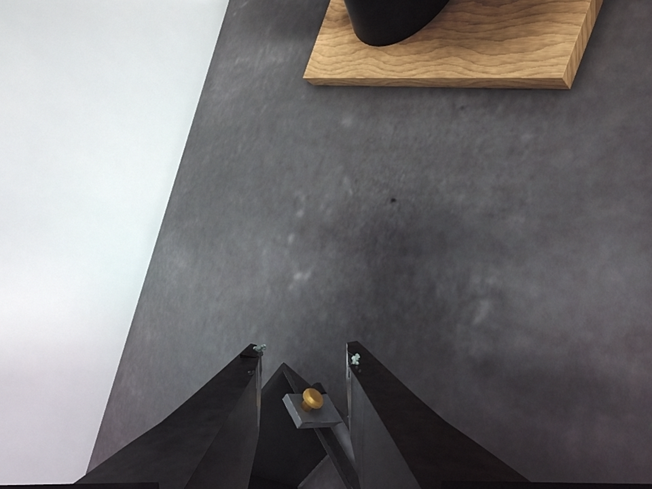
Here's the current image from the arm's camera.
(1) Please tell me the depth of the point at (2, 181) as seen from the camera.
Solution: The camera is 41.2 centimetres from the point at (2, 181).
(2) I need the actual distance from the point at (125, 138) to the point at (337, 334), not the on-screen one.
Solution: About 32.4 centimetres.
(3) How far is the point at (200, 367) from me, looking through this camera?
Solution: Depth: 38.4 centimetres.
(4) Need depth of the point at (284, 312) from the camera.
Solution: It's roughly 33.3 centimetres from the lens.
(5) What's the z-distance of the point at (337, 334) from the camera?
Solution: The depth is 29.7 centimetres.
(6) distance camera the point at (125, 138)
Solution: Somewhere near 48.0 centimetres.
